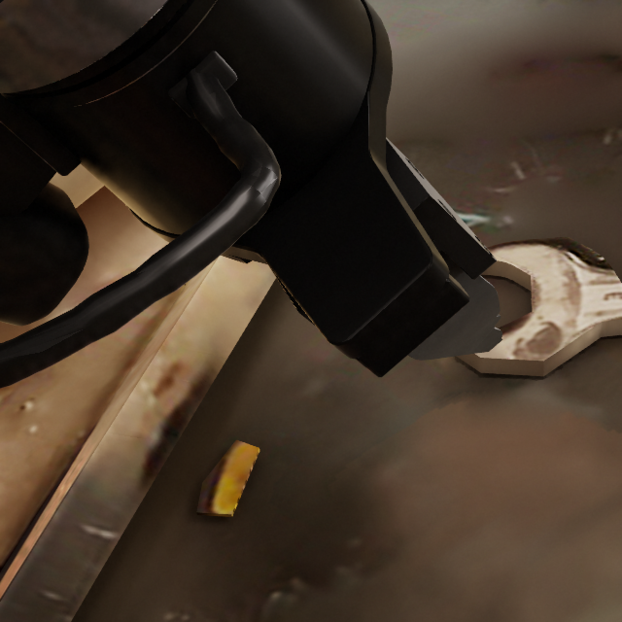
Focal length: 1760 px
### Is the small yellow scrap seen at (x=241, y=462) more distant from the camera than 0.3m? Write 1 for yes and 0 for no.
1

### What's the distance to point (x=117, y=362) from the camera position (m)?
around 0.567m

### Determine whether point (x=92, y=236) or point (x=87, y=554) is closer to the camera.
point (x=87, y=554)

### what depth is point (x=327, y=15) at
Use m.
around 0.345m

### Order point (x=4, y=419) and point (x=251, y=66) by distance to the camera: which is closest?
point (x=251, y=66)

